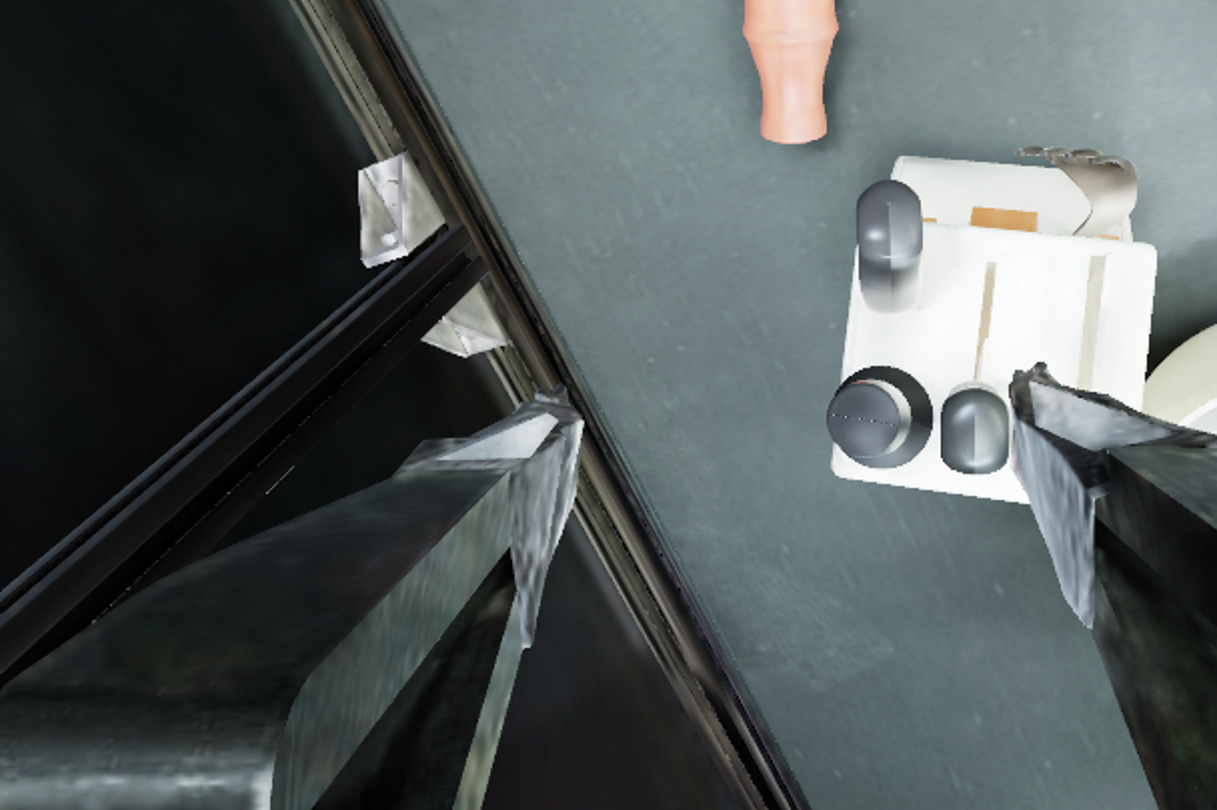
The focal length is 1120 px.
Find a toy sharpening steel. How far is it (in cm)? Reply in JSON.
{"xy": [879, 427], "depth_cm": 21.8}
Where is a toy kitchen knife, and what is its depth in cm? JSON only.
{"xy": [973, 441], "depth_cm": 21.4}
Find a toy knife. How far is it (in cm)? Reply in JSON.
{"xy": [893, 289], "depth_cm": 23.6}
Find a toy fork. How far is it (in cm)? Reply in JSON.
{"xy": [1097, 177], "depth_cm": 28.9}
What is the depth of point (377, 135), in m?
0.393
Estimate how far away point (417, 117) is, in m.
0.393
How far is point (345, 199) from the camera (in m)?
0.382
